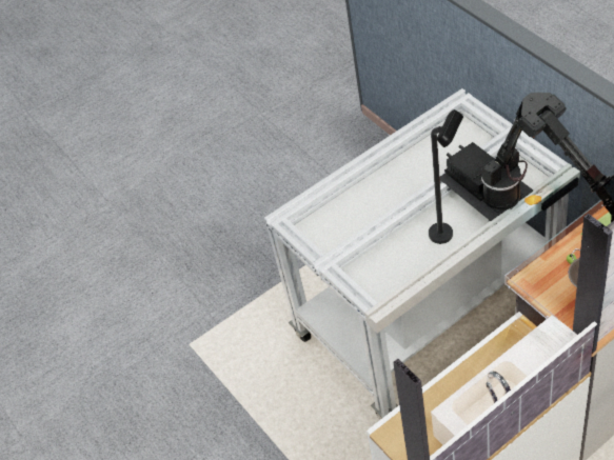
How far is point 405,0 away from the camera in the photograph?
109.52 inches

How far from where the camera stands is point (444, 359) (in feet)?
8.994

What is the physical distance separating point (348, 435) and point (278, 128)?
1.195 meters

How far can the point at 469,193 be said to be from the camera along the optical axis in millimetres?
2405

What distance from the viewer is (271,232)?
2.481 metres

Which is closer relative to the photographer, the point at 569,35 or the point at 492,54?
the point at 492,54

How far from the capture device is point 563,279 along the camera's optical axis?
7.278ft

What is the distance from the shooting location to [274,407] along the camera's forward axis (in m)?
2.728

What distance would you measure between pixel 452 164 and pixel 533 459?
0.717 meters

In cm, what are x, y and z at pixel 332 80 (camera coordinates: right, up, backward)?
(9.1, 52.6, -354.7)

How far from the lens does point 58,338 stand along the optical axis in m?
2.989

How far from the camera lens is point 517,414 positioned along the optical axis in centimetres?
201.8

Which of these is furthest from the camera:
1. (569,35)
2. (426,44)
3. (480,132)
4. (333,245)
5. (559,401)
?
(569,35)

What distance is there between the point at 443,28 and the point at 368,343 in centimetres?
90.7

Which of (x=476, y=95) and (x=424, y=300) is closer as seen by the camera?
(x=424, y=300)

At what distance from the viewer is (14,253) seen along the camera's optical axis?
3230mm

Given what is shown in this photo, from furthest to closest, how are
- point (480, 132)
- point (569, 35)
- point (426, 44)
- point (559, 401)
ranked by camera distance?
point (569, 35) > point (426, 44) > point (480, 132) > point (559, 401)

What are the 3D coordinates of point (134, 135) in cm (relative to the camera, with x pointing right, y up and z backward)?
(-58.1, 32.3, -350.3)

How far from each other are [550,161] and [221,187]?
121.4 cm

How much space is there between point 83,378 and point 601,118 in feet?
5.179

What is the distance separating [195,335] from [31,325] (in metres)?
0.494

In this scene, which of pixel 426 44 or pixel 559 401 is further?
pixel 426 44

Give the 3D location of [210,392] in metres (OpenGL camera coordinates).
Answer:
(-0.260, -0.441, -2.793)
